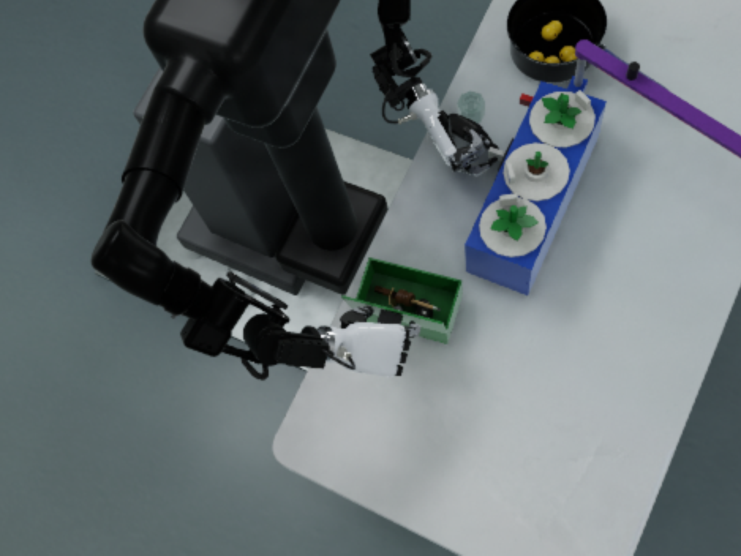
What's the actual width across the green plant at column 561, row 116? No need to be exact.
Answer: 0.1 m.
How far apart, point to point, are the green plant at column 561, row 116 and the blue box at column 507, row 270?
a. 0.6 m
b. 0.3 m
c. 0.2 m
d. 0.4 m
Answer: b. 0.3 m
